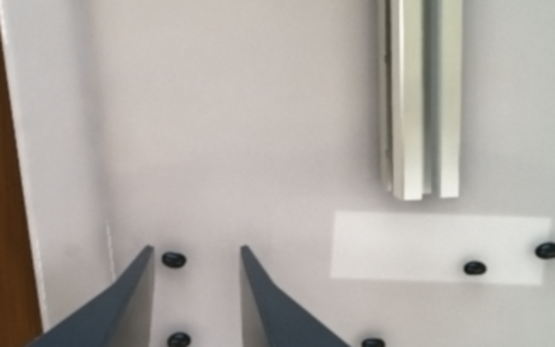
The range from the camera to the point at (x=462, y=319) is 7.6 inches.
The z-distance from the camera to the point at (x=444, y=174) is 6.2 inches.
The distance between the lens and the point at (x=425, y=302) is 7.5 inches.
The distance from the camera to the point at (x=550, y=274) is 7.6 inches.
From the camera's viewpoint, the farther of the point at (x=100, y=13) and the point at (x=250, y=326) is the point at (x=100, y=13).
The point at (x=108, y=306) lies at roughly 3.9 inches from the camera.
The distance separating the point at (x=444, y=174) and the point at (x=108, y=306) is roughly 4.5 inches.
